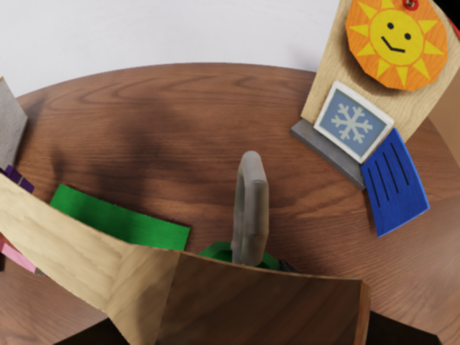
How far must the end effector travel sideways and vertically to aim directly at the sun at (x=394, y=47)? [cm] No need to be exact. right: 16 / up: 15
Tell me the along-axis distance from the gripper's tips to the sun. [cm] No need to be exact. 8
